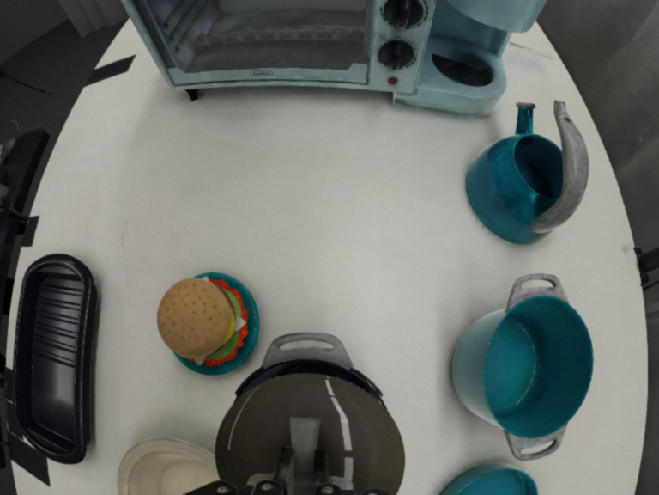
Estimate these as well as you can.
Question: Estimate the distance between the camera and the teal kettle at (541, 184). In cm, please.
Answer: roughly 32.7 cm

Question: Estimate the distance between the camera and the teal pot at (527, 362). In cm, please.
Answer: roughly 26.7 cm

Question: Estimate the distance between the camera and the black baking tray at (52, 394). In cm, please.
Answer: roughly 26.2 cm

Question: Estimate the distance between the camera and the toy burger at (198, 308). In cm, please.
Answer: roughly 22.7 cm

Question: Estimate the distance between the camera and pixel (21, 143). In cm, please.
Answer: roughly 37.8 cm

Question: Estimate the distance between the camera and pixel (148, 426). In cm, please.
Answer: roughly 25.9 cm

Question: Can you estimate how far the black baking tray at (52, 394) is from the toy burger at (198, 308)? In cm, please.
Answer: roughly 28.7 cm

